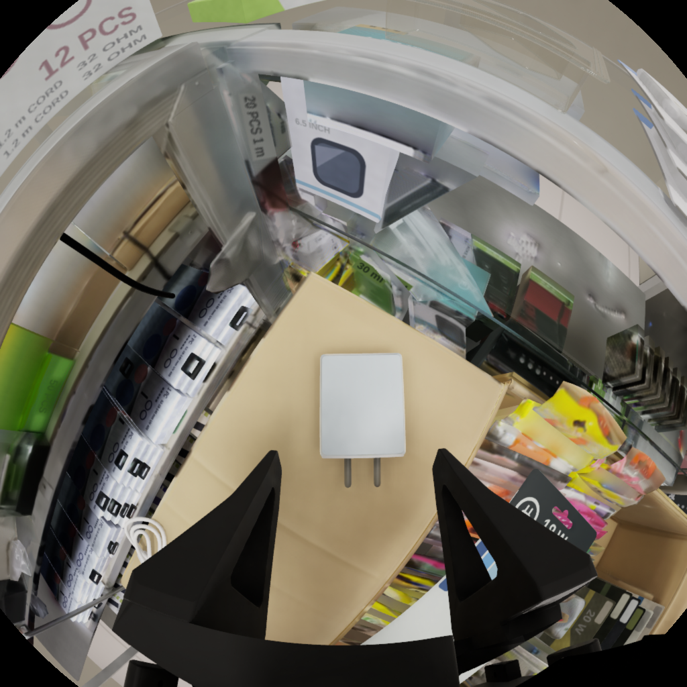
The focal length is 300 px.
[request] Find the distance between the wall charger adapter at (372, 394) and the camera. Reply in plain English.
[reply] From the lens, the wall charger adapter at (372, 394) is about 15.8 centimeters away.
[request] I'd like the distance from the camera to point (374, 606). Reply in plain English.
[reply] The camera sees point (374, 606) at a depth of 15.2 centimeters.
[request] What's the camera's distance to the clear plastic tray at (451, 23)? Reply in plain English.
[reply] The distance from the camera to the clear plastic tray at (451, 23) comes out to 6.8 centimeters.
[request] Guess how far point (518, 437) is from the lens. Reply in plain English.
[reply] In this image, the depth of point (518, 437) is roughly 18.2 centimeters.
[request] Compute the depth of point (372, 183) in camera coordinates. Reply in plain English.
[reply] Point (372, 183) sits 22.8 centimeters from the camera.
[request] Let me know the depth of point (314, 33). Reply in plain English.
[reply] Point (314, 33) appears at a camera distance of 10.1 centimeters.
